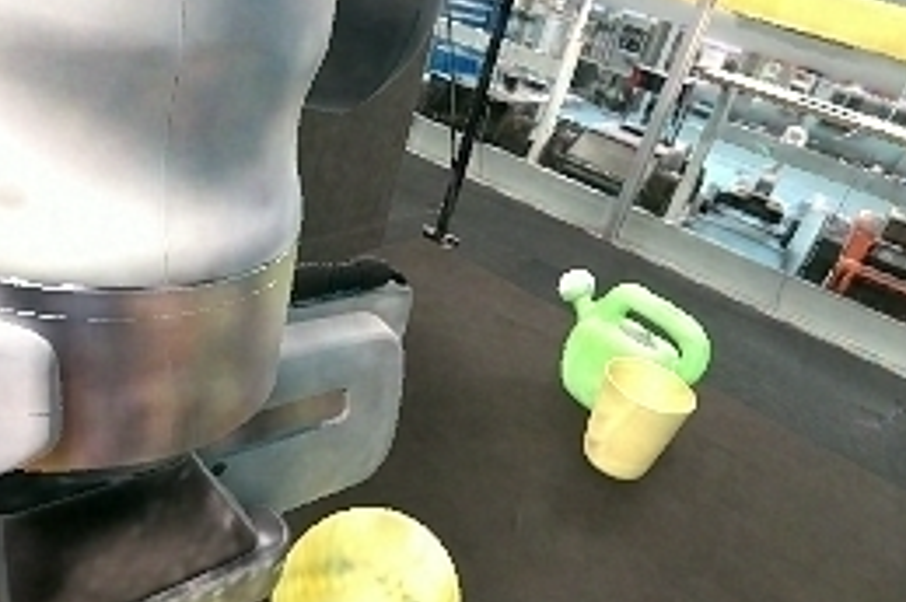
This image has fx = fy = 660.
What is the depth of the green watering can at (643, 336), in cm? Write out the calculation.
Real size ≈ 12.3 cm
Endpoints: (566, 340), (703, 334)
Size in the image = sqrt((703 - 566)^2 + (340 - 334)^2) = 137 px
Distance = focal length * real size / size in the image = 660 * 12.3 / 137 = 59.3 cm
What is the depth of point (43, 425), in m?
0.13
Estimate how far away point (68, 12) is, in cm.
9.4
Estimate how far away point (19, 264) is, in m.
0.11
